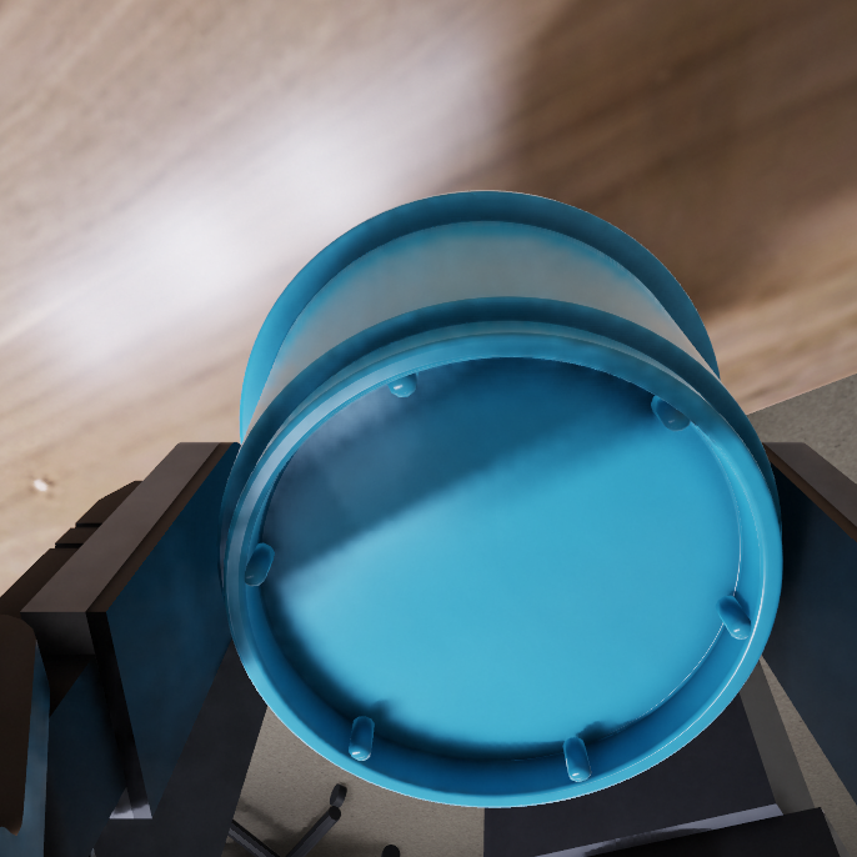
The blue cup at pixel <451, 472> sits 2.7 inches from the camera.
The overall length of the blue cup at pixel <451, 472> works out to 3.0 inches.
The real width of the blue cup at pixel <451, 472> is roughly 2.1 inches.
